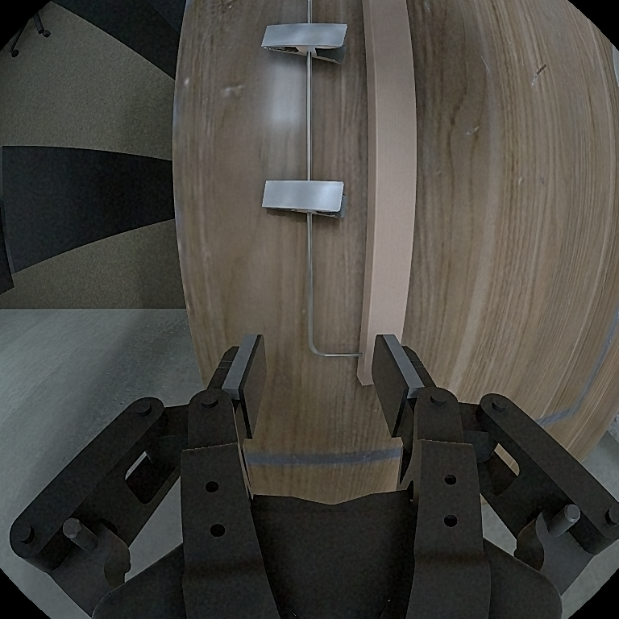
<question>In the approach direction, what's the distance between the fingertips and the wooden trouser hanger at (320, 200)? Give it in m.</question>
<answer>about 0.06 m</answer>
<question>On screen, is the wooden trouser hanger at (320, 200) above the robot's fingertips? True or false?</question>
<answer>true</answer>
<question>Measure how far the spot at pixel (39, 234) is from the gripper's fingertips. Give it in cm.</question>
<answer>about 35 cm</answer>
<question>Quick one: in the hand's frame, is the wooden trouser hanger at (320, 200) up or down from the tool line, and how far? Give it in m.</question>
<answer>up 0.06 m</answer>
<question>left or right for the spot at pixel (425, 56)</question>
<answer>right</answer>
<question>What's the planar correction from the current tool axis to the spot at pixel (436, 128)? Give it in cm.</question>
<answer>right 8 cm, up 11 cm</answer>
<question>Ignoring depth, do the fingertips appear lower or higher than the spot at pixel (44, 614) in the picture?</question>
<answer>higher</answer>
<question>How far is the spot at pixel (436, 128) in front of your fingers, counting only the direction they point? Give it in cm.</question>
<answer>about 8 cm</answer>
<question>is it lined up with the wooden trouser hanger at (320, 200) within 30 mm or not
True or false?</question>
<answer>false</answer>
